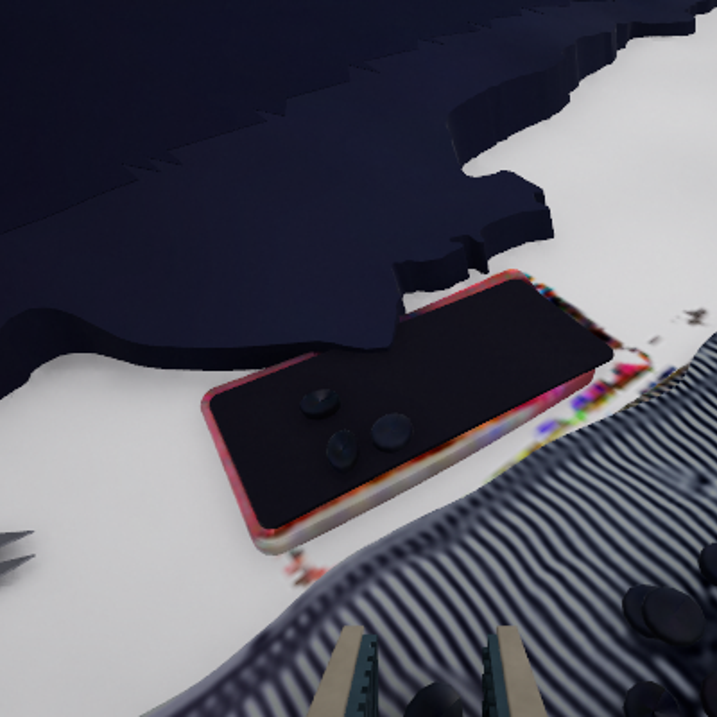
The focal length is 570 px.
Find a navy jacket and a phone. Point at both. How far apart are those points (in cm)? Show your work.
Navy jacket: pixel (246, 291), depth ≈ 24.7 cm
Phone: pixel (472, 361), depth ≈ 23.0 cm
Difference across the image ≈ 10.1 cm
Depth difference = 24.7 - 23.0 = 1.7 cm
Straight-line distance = sqrt(difference across the image^2 + depth difference^2) = sqrt(10.1^2 + 1.7^2) = 10.2 cm
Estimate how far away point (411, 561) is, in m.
0.170
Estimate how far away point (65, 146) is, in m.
0.267
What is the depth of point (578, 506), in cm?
18.8
